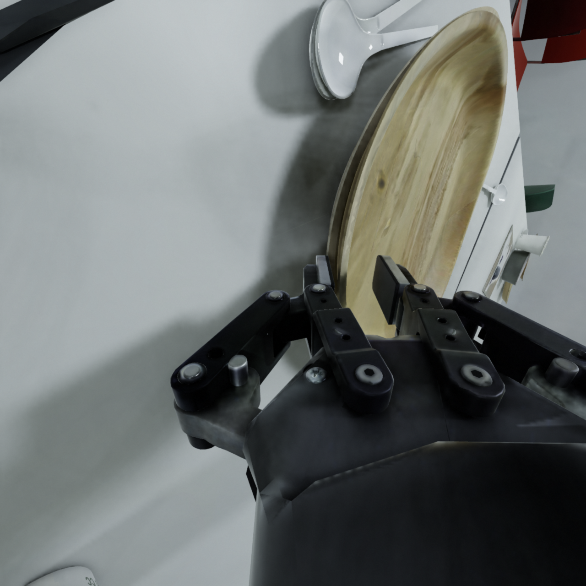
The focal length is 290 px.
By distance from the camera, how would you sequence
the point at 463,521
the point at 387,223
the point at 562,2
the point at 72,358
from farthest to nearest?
the point at 562,2
the point at 387,223
the point at 72,358
the point at 463,521

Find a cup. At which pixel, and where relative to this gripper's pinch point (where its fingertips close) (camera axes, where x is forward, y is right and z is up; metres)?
(530,241), offset (0.926, 0.849, 0.180)

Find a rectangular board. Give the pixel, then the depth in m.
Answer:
(503, 253), 0.947 m

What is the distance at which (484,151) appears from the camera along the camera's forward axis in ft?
0.933

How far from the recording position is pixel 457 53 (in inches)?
7.16

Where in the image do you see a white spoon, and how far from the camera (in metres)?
(338, 19), 0.136 metres

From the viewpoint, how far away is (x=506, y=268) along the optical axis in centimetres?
115.2

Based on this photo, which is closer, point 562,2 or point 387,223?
point 387,223

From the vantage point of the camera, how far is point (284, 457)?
0.062 metres

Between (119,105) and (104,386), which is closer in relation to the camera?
(119,105)

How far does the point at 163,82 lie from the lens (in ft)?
0.326

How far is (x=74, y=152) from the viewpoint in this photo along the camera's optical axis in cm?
8.9

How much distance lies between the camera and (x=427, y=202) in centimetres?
26.2

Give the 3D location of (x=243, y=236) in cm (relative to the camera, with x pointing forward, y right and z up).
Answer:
(14.7, -2.5, 2.8)

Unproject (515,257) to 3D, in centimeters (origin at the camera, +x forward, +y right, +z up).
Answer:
(113.6, 85.8, 13.7)

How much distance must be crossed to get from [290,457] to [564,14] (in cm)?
157.5

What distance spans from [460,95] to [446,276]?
17.8 centimetres

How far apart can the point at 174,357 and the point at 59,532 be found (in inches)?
3.44

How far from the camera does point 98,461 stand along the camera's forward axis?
131mm

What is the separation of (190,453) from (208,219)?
136 mm
